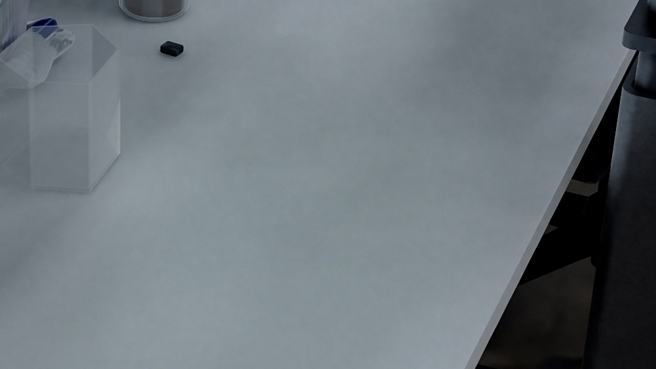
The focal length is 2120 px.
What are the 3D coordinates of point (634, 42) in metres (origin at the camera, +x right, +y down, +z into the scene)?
(0.257, -0.119, 1.778)

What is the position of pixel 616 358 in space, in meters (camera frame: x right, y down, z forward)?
(0.263, 0.159, 1.937)

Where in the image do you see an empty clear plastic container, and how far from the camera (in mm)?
[35,124], 1772 mm

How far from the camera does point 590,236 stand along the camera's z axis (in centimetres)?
299.4

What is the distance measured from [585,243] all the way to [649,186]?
1158 mm

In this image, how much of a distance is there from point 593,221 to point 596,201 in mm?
35

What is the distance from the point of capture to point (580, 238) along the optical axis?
298.7 cm

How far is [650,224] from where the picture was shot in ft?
6.100

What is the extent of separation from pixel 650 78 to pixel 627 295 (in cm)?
21.3

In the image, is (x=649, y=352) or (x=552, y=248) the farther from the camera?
(x=552, y=248)

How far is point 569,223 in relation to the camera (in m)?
3.012

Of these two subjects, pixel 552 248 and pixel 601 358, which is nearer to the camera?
pixel 601 358

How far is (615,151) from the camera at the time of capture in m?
1.844

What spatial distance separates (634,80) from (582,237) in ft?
3.826

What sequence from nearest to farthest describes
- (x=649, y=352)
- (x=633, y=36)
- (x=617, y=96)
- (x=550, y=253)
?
(x=633, y=36)
(x=649, y=352)
(x=617, y=96)
(x=550, y=253)

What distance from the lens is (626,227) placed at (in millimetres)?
1869

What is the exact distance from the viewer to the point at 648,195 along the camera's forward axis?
1846 millimetres

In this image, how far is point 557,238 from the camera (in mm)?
2983
